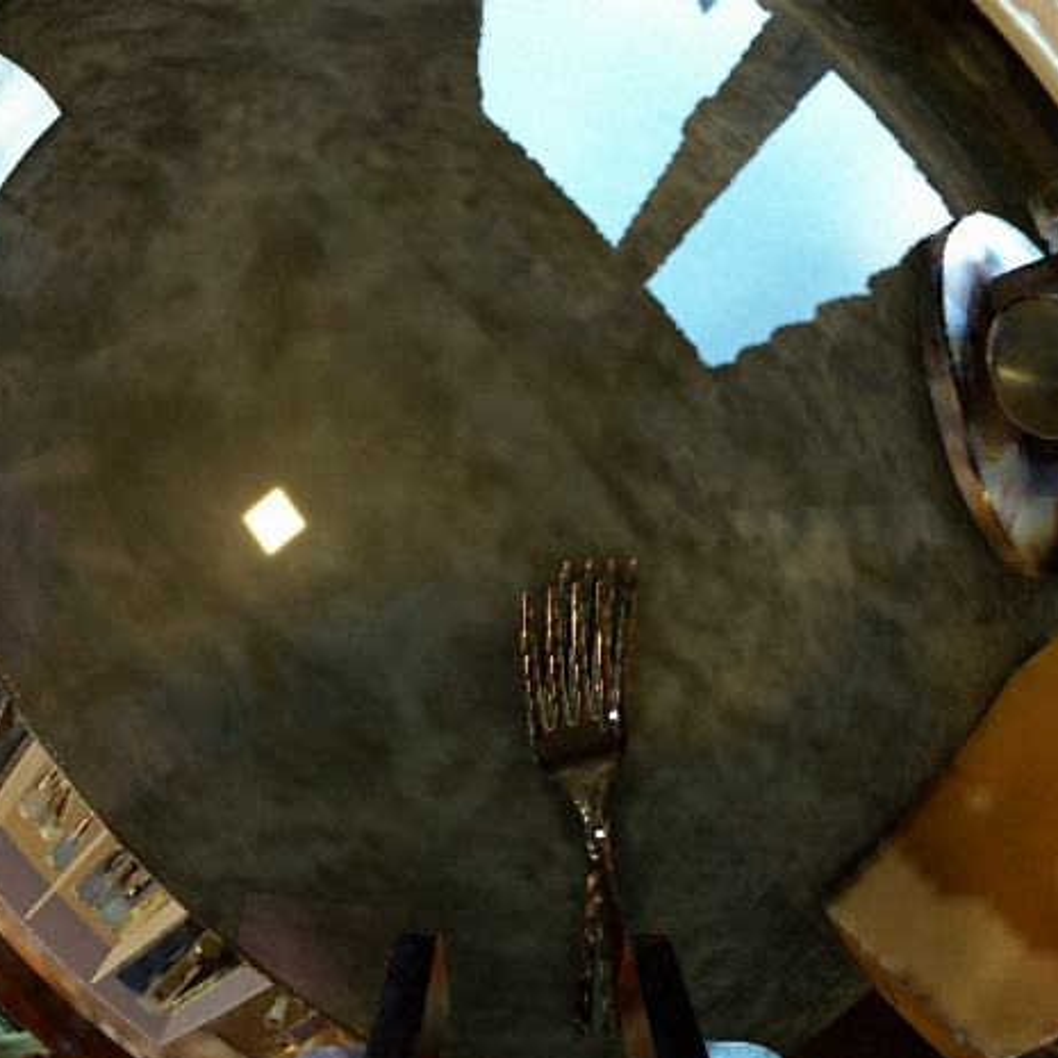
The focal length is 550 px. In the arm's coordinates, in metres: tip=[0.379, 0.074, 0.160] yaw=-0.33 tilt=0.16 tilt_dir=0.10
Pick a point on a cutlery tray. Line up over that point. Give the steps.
Cutlery tray: pixel (80, 936)
Spot straight below the gripper: (497, 790)
Error right in the picture ~ -0.327 m
Error up in the picture ~ -0.224 m
Picture right, in the arm's axes = (cos(yaw), sin(yaw)) = (cos(-0.33), sin(-0.33)) = (0.946, -0.324)
Picture up, in the arm's axes = (-sin(yaw), cos(yaw)) = (0.324, 0.946)
Move = error right * picture right + error up * picture up = -0.327 * (0.946, -0.324) + (-0.224) * (0.324, 0.946) = (-0.382, -0.106) m
Goal = tip + move = (0.379, 0.074) + (-0.382, -0.106) = (-0.003, -0.032) m
Length of the move = sqrt((-0.382)**2 + (-0.106)**2) = 0.396 m
Lined up already (within 0.02 m)? 0.396 >= 0.02, so no
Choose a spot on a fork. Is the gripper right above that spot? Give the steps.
Fork: pixel (624, 620)
Spot straight below the gripper: (497, 790)
Error right in the picture ~ 0.031 m
Error up in the picture ~ 0.056 m
Picture right, in the arm's axes = (cos(yaw), sin(yaw)) = (cos(-0.33), sin(-0.33)) = (0.946, -0.324)
Picture up, in the arm's axes = (-sin(yaw), cos(yaw)) = (0.324, 0.946)
Move = error right * picture right + error up * picture up = 0.031 * (0.946, -0.324) + 0.056 * (0.324, 0.946) = (0.047, 0.043) m
Goal = tip + move = (0.379, 0.074) + (0.047, 0.043) = (0.426, 0.117) m
Length of the move = sqrt(0.047**2 + 0.043**2) = 0.064 m
Lined up (within 0.02 m)? 0.064 >= 0.02, so no
